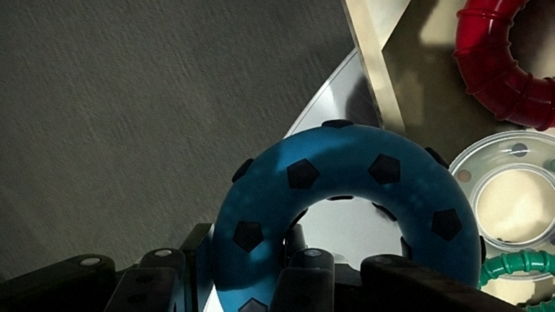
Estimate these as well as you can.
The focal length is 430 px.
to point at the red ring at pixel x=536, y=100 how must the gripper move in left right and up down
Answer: Move 13.8 cm to the right and 5.8 cm up to align with the red ring at pixel x=536, y=100.
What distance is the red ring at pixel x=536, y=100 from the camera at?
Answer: Somewhere near 21.0 cm.
